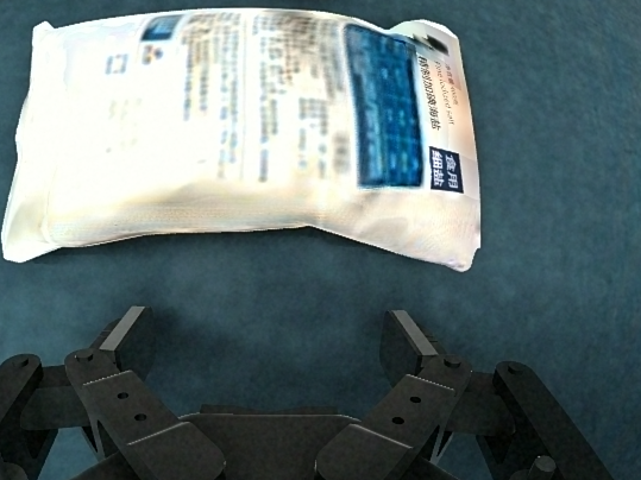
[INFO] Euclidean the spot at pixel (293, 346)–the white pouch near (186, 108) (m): 0.10
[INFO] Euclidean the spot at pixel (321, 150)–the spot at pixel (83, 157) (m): 0.07
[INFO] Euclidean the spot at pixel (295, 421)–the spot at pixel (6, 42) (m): 0.22
